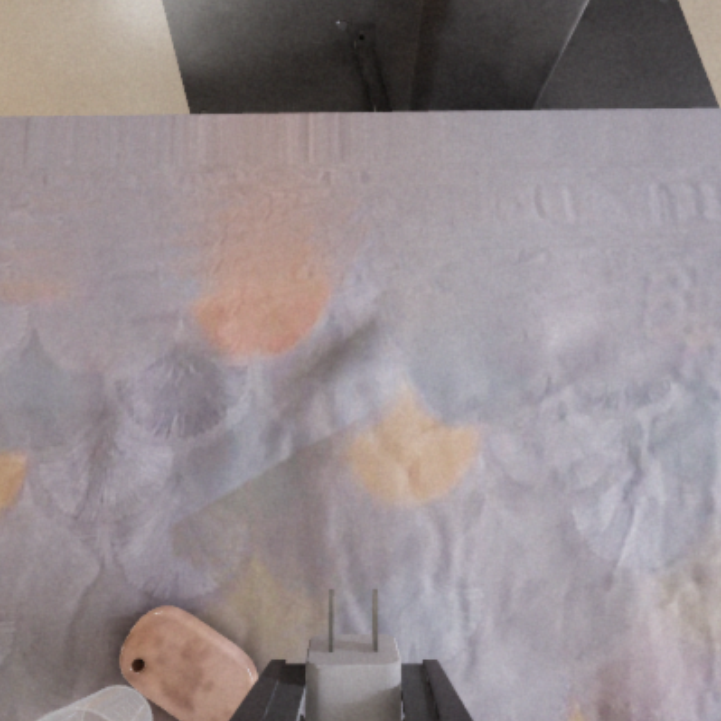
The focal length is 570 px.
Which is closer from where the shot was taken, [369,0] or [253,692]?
[253,692]

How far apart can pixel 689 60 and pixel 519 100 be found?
0.244 m

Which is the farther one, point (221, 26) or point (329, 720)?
point (221, 26)

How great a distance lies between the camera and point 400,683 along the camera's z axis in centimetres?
15.3

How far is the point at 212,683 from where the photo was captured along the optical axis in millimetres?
221

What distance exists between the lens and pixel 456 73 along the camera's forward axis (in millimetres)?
491

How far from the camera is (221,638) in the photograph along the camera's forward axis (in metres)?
0.228

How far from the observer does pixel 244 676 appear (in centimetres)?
22.2

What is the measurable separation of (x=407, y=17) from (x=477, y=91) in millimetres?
94

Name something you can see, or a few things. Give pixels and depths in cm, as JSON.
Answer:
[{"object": "pink rounded oblong block", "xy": [185, 685], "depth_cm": 22.1}]

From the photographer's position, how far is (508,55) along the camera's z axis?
486mm

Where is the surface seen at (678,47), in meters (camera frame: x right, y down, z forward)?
(0.357, -0.350, 0.647)

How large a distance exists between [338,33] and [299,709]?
0.684 m

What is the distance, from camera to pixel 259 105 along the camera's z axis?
0.636m

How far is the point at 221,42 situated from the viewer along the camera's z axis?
2.130 feet

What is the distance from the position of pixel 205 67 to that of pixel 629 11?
0.482 meters

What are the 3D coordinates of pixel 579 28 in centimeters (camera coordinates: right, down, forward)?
(24.6, -37.4, 65.1)

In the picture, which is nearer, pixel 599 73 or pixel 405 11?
pixel 405 11
